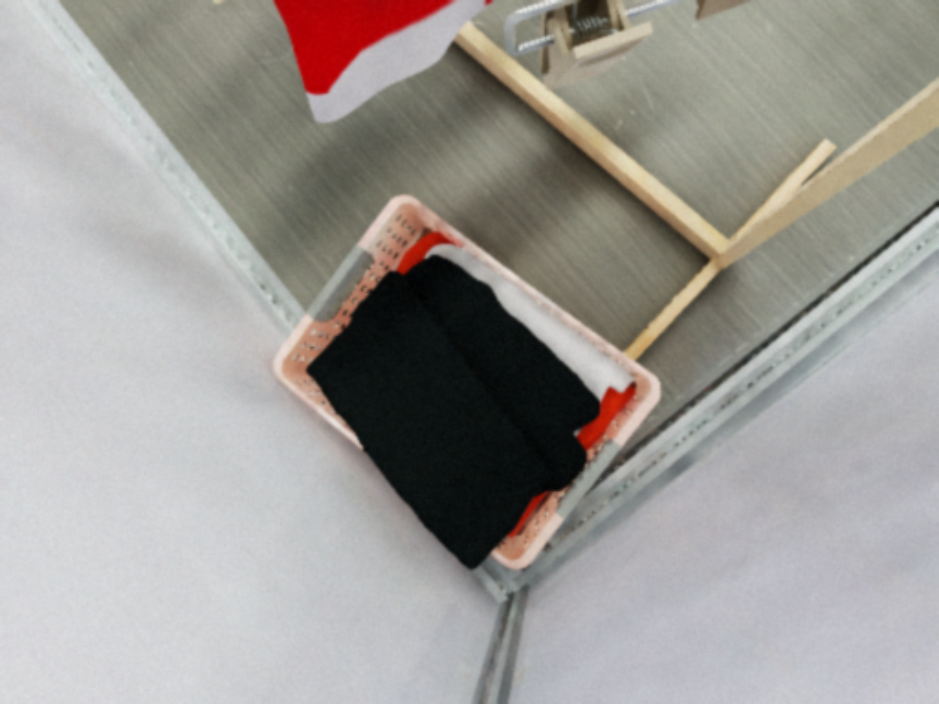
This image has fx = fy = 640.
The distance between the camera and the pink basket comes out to 58.9 cm.
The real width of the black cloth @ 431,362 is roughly 24.0 cm.
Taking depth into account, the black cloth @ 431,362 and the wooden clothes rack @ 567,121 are 26.3 cm apart.
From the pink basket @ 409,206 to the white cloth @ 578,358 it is 20.8 cm.
